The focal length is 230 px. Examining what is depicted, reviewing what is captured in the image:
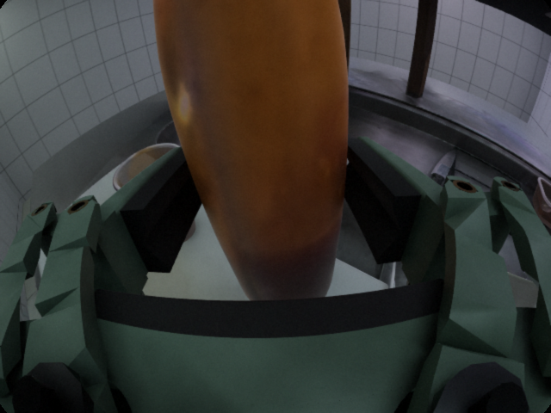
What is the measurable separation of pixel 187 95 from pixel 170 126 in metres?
0.42

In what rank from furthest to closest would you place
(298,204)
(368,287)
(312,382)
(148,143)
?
1. (148,143)
2. (368,287)
3. (298,204)
4. (312,382)

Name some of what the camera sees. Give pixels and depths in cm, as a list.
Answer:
- black handled knife [443,165]: 35.9 cm

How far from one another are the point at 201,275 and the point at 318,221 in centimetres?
19.5

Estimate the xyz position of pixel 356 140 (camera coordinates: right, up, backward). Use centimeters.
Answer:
(3.2, 2.6, -8.6)

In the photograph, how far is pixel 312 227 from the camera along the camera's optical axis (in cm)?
7.8

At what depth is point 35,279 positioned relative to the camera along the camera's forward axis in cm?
23.1

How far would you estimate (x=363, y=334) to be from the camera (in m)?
0.02

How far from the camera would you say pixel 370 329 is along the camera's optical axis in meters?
0.02

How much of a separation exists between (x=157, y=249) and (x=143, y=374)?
0.04 m

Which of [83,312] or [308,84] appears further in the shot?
[308,84]

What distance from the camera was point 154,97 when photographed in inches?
29.94

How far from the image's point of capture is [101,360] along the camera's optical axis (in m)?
0.02

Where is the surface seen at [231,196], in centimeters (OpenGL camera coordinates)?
(-1.3, 0.3, -6.5)

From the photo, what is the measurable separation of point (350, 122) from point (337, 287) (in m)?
0.40

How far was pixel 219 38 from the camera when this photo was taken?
0.119ft

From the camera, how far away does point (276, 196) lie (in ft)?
0.21

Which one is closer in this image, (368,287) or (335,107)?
(335,107)
